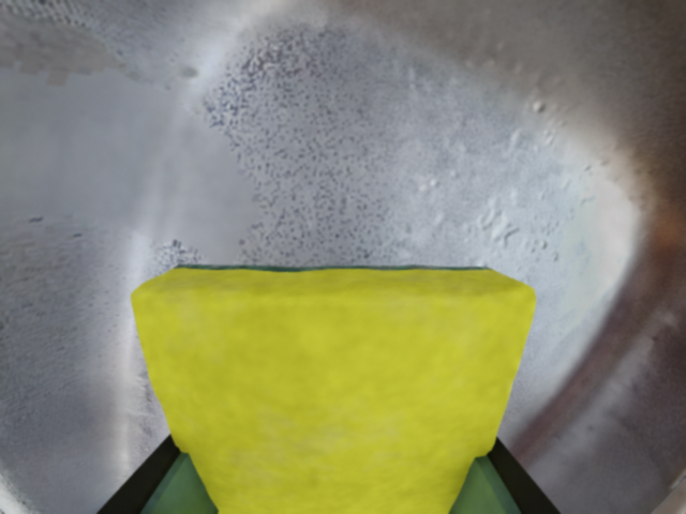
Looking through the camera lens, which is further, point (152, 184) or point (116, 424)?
point (116, 424)

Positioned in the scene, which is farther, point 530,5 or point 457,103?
point 457,103

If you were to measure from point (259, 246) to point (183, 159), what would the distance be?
5.9 centimetres

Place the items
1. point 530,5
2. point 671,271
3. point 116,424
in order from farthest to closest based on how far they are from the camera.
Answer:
point 116,424 → point 671,271 → point 530,5

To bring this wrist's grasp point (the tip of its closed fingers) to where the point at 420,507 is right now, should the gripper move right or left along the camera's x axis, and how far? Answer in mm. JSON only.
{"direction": "right", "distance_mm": 23}

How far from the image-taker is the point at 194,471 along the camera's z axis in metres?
0.05

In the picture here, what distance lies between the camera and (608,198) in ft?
0.39

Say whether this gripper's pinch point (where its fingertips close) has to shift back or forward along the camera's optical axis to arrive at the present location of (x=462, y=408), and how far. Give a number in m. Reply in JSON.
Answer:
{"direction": "back", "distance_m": 0.021}

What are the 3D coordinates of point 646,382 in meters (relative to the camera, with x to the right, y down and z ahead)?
(0.194, 0.080, 0.105)

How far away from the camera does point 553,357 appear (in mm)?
154

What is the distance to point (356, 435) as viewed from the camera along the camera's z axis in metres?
0.05

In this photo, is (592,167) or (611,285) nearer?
(592,167)

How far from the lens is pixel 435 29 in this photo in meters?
0.10

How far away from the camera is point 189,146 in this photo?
0.12 meters

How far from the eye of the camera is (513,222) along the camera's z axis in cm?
13.2

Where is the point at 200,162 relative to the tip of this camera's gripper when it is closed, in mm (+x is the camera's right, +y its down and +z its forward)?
(-67, -104, 60)

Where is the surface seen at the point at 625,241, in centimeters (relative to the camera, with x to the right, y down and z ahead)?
(17.6, -1.0, 12.6)

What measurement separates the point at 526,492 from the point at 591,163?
0.496 feet

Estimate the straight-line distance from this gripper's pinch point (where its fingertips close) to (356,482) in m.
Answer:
0.02

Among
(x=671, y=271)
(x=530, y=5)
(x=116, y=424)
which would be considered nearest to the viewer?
(x=530, y=5)

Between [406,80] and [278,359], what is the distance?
0.13 meters

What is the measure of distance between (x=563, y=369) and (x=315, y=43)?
0.24m

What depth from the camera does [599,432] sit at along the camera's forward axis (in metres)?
0.12

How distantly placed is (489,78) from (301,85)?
8.6cm

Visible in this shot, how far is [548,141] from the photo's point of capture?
114 mm

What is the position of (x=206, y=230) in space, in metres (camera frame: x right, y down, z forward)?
(-0.069, -0.013, 0.140)

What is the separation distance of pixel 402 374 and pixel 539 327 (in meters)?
0.15
